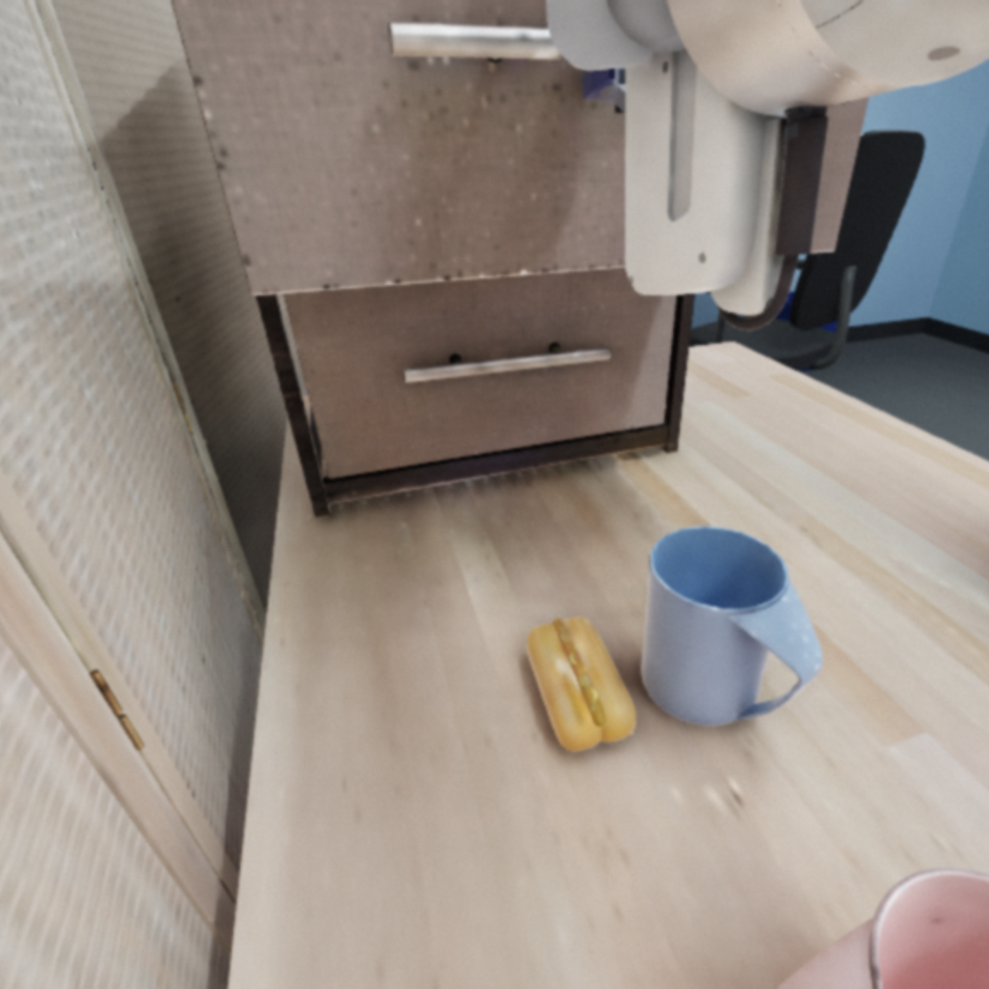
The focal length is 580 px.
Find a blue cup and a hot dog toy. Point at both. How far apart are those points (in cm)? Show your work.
Blue cup: at (723, 636), depth ~ 31.9 cm
Hot dog toy: at (588, 713), depth ~ 34.2 cm
Offset in the image plane ~ 9.0 cm
Depth offset = 34.2 - 31.9 = 2.3 cm
Distance = sqrt(offset in the image plane**2 + depth offset**2) = sqrt(9.0**2 + 2.3**2) = 9.3 cm
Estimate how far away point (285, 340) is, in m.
0.48
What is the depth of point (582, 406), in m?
0.61
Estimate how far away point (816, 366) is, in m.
2.00
